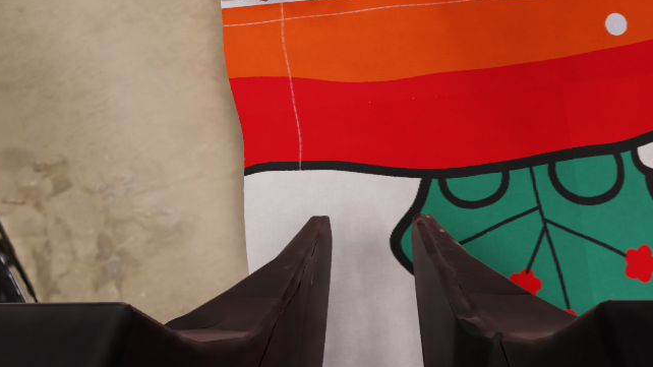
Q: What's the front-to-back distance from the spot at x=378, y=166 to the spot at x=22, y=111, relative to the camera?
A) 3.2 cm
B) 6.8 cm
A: A
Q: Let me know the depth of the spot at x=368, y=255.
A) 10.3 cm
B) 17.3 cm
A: B
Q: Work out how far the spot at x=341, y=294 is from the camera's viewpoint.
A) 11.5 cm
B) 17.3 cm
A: B
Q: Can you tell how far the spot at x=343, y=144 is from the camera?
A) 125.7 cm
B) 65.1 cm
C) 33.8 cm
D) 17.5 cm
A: D
